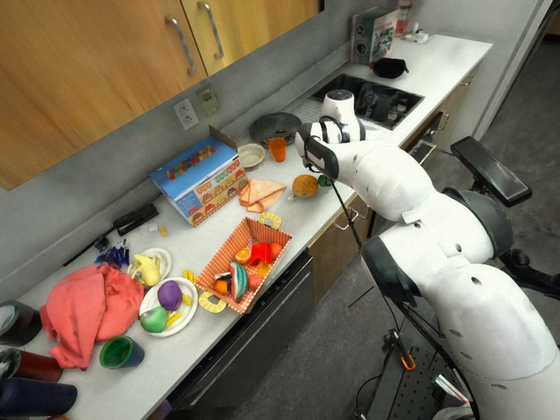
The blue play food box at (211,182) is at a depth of 37.1 inches.
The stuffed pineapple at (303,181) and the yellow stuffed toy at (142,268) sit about 24.1 inches from each other.
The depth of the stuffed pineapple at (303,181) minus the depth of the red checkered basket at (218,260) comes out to 5.5 inches.
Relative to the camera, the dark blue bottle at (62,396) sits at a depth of 26.8 inches.
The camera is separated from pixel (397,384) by 28.4 inches.
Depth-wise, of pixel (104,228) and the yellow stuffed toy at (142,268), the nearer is the yellow stuffed toy at (142,268).
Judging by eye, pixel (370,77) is 57.5 inches from the camera.
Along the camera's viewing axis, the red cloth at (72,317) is 29.7 inches out.
